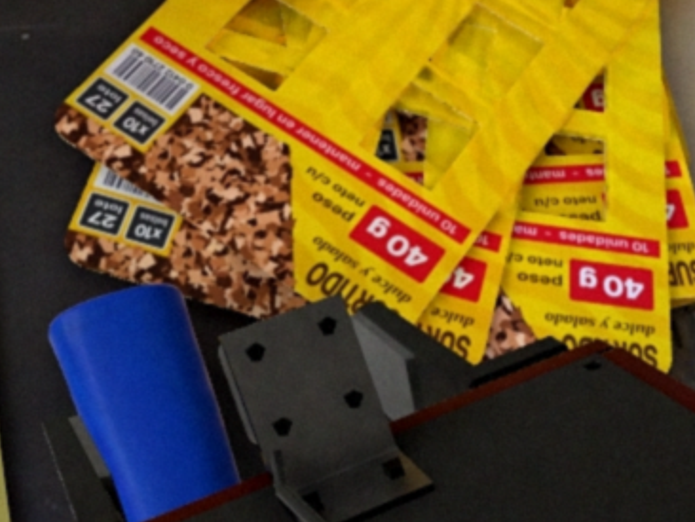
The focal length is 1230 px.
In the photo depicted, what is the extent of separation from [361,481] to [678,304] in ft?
0.92

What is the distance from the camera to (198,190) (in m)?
0.48

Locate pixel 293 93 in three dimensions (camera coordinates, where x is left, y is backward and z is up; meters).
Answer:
(0.022, -0.506, 0.068)

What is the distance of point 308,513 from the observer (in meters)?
0.23

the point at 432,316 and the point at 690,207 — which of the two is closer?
the point at 432,316

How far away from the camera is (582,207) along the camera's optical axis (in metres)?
0.50

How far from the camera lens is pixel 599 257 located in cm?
49.1

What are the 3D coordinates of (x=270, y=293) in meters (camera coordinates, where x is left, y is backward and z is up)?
(0.029, -0.464, -0.012)

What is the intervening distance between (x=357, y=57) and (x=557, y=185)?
0.10 m

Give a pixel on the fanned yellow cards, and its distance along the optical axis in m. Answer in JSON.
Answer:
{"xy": [169, 247], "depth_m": 0.468}

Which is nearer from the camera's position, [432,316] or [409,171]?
[432,316]

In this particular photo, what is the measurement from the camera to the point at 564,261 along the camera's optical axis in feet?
1.60

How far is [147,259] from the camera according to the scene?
465 millimetres

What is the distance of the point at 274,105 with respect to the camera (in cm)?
50.2

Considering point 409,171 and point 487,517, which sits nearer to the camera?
point 487,517

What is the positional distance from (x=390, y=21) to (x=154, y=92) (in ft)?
0.35

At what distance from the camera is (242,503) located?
9.86 inches

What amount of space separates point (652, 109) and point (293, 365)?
326mm
